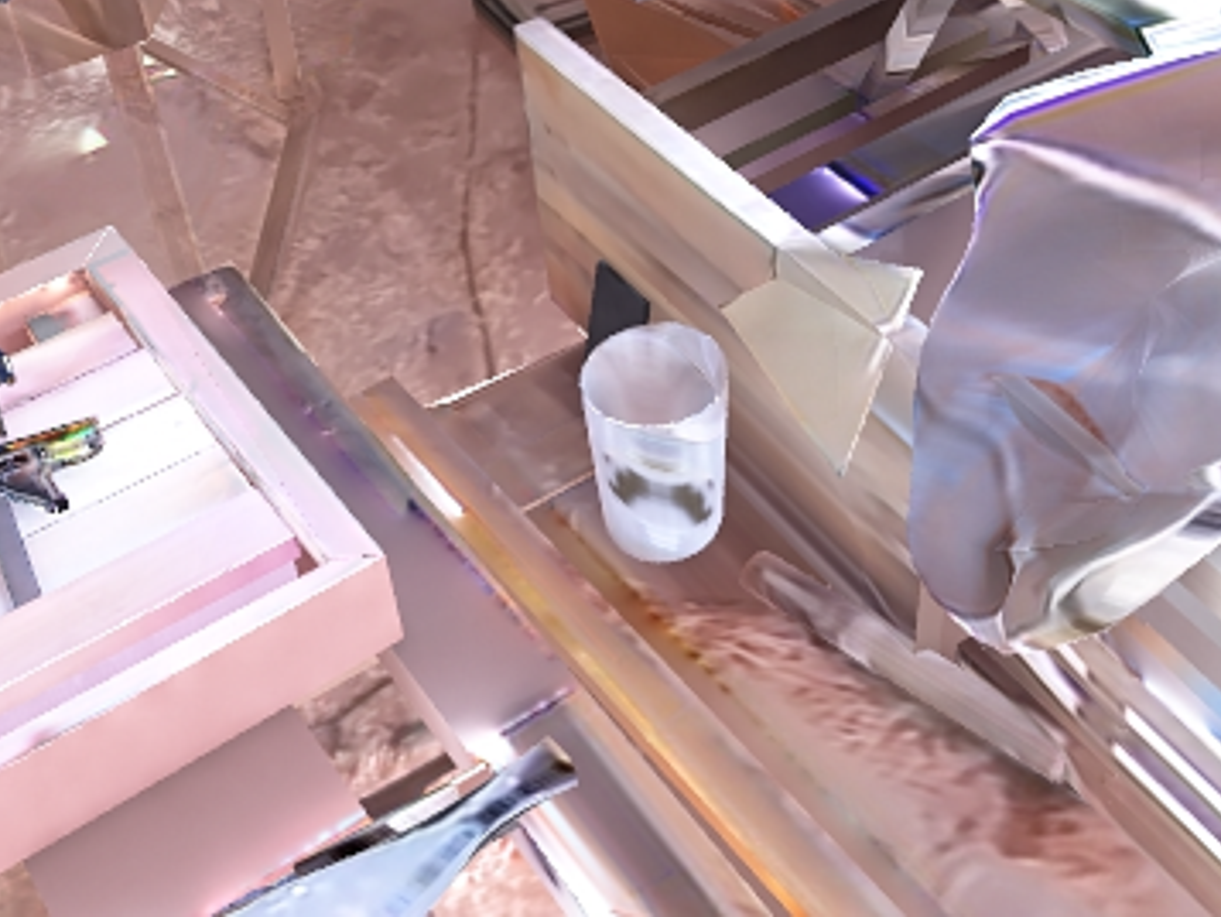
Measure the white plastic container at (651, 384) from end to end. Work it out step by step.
Actual size ~ 21.5 cm
Edges: (654, 325), (654, 560)
Size in the image = 560 - 325 = 235 px
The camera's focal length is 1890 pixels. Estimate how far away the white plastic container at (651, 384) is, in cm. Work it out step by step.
Distance from the camera = focal length * actual size / size in the image = 1890 * 21.5 / 235 = 172.9 cm
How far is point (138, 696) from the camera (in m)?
1.434
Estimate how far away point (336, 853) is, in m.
1.421
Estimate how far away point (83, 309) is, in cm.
180.1
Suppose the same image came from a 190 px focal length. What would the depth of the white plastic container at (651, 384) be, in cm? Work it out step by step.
Distance from the camera = focal length * actual size / size in the image = 190 * 21.5 / 235 = 17.4 cm
